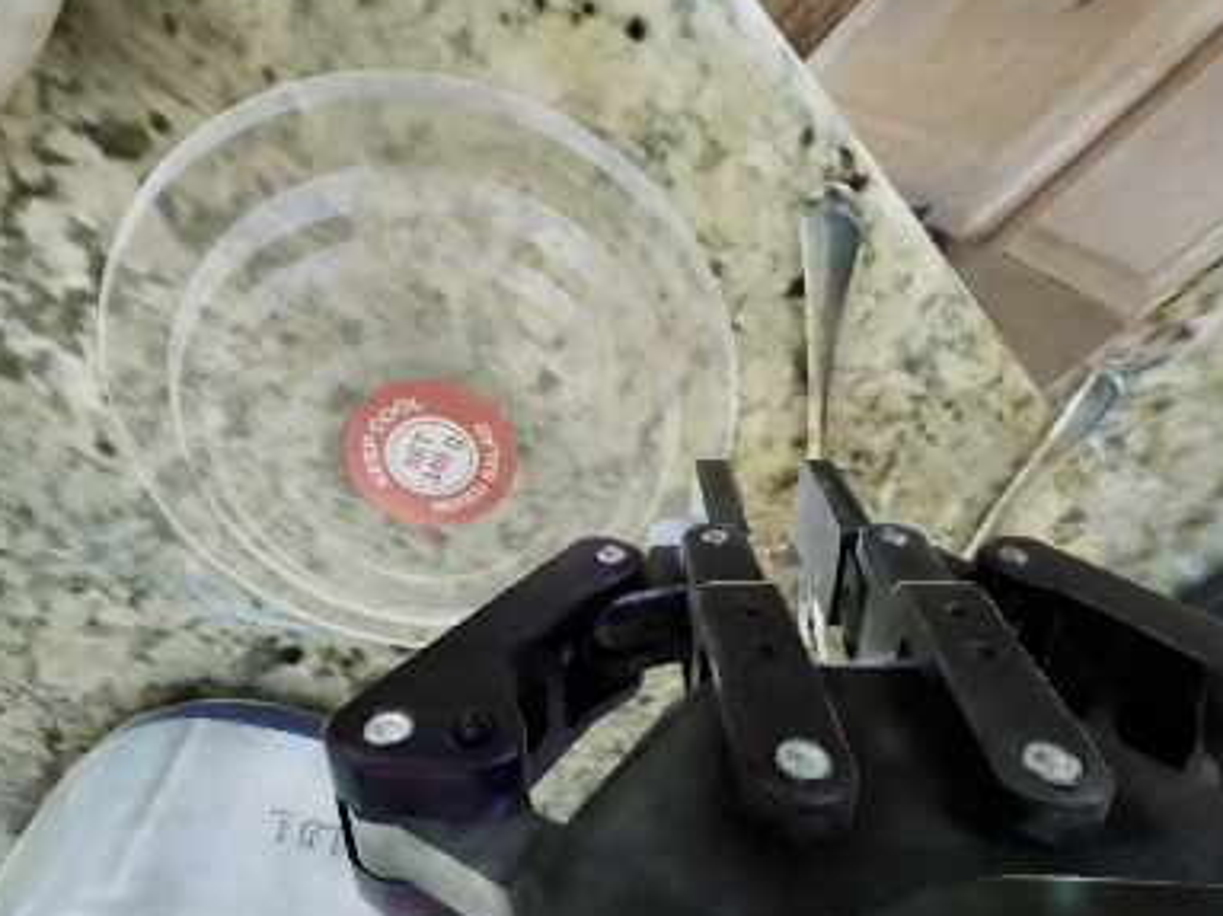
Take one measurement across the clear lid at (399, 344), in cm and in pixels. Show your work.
True size ~ 20.2 cm
Edges: (131, 460), (683, 223)
Size in the image = sqrt((683 - 131)**2 + (460 - 223)**2) = 601 px
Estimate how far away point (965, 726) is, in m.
0.082
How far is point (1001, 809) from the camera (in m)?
0.075
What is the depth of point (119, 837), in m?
0.260
